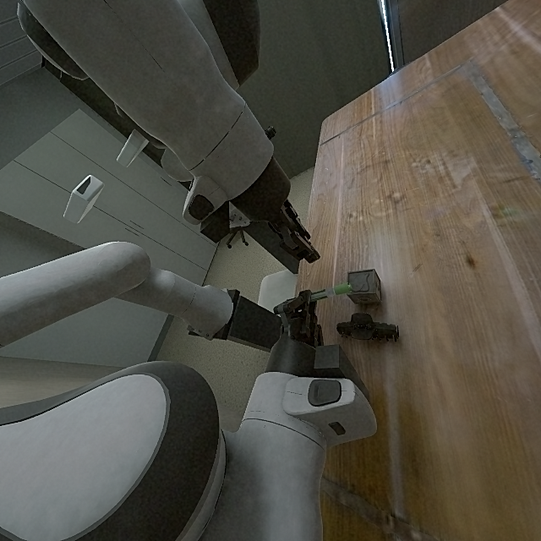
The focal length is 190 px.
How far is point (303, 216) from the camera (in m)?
2.040
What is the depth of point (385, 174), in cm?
53.7
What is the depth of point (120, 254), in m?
0.371
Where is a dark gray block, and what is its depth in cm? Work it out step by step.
Pixel: (368, 285)
Opposite edges: (363, 269), (364, 303)
Apparent size = sqrt((364 - 363)^2 + (303 - 269)^2) = 34 px
Actual size ≈ 7.2 cm
Depth = focal length * actual size / apparent size = 190 * 7.2 / 34 = 40.2 cm
